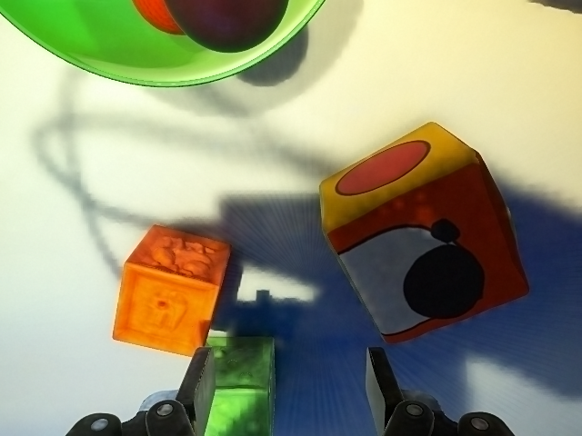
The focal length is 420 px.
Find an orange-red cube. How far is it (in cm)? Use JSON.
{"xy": [190, 269], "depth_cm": 24.2}
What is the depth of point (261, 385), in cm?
26.8
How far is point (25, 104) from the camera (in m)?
0.25
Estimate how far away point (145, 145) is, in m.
0.26
